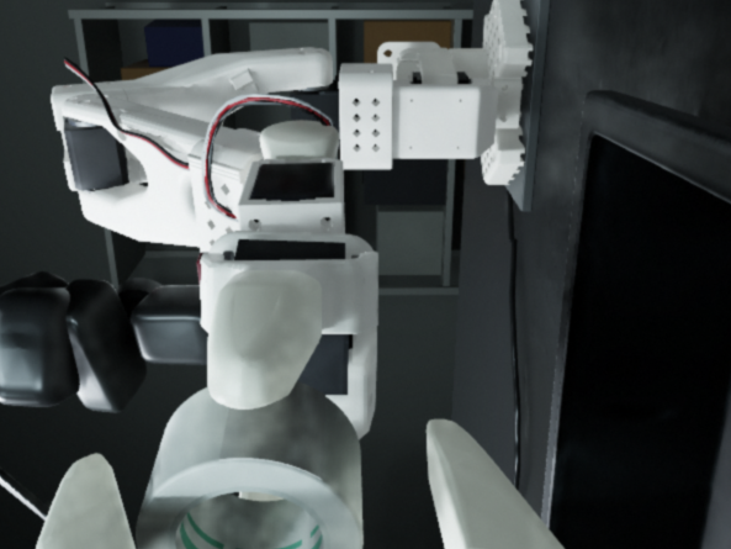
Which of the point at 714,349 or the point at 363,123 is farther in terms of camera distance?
the point at 363,123

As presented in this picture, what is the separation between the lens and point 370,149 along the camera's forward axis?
1.331 feet

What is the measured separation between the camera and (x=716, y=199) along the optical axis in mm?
182

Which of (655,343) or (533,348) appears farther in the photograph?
(533,348)

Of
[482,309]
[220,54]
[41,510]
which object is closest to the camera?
[41,510]

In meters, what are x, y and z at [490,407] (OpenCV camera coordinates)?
(0.096, 0.103, 0.587)

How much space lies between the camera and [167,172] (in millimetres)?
318

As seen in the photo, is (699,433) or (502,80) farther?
(502,80)

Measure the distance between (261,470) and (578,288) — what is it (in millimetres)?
101

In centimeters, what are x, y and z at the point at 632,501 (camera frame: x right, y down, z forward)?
(7.5, 6.4, 21.3)

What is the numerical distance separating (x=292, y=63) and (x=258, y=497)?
266 millimetres

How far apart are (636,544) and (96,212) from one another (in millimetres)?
275

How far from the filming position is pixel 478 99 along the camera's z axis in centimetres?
39.5

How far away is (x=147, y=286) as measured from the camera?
0.248m

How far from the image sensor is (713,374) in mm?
199

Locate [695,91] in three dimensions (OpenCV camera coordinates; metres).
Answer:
(0.099, -0.055, 0.227)

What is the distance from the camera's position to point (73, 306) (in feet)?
0.737

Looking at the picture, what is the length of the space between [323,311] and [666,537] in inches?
4.81

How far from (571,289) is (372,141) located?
0.229m

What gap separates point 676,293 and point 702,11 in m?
0.090

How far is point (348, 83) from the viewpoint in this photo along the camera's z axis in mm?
390

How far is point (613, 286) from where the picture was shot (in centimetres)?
19.1

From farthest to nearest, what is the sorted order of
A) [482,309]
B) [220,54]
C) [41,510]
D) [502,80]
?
[482,309] → [502,80] → [220,54] → [41,510]
